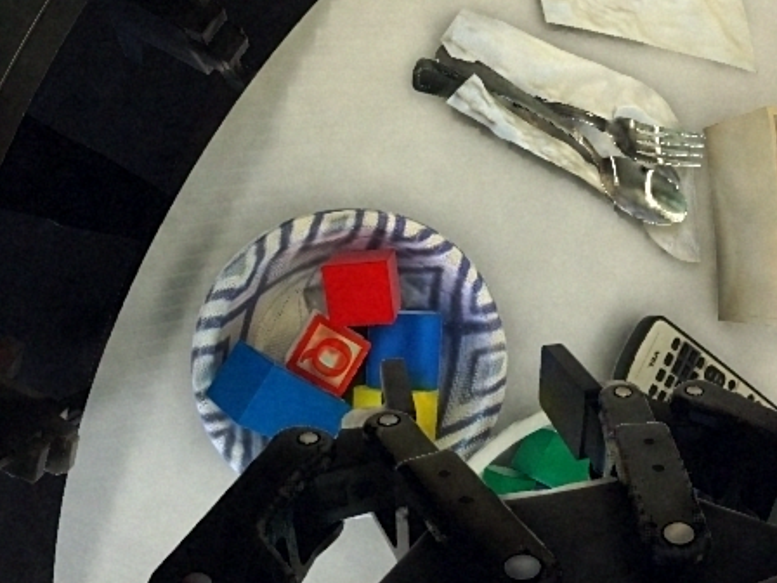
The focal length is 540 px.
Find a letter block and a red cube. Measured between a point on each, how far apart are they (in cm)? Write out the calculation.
Letter block: at (330, 351), depth ≈ 24.5 cm
Red cube: at (372, 287), depth ≈ 23.6 cm
Difference in the image plane ≈ 3.7 cm
Depth difference = 24.5 - 23.6 = 0.9 cm
Straight-line distance = √(difference in the image plane² + depth difference²) = √(3.7² + 0.9²) = 3.8 cm
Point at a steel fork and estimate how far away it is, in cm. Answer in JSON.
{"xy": [628, 137], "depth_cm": 30.5}
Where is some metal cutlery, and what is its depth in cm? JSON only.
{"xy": [661, 195], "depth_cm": 29.5}
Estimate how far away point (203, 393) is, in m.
0.23
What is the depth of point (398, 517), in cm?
9.6
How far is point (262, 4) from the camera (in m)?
1.04
